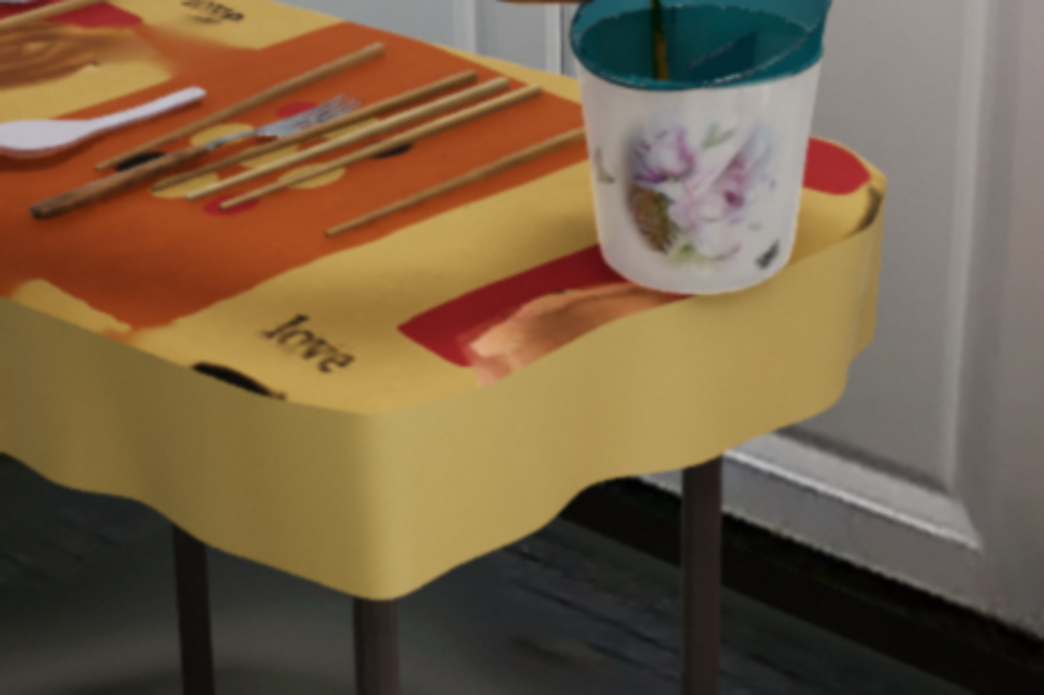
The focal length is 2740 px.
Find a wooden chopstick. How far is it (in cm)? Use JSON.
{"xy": [340, 141], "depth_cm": 146.8}
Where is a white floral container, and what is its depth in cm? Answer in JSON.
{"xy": [662, 220], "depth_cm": 127.9}
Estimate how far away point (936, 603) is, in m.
1.87
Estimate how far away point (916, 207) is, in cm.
178.5
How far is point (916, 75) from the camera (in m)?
1.75
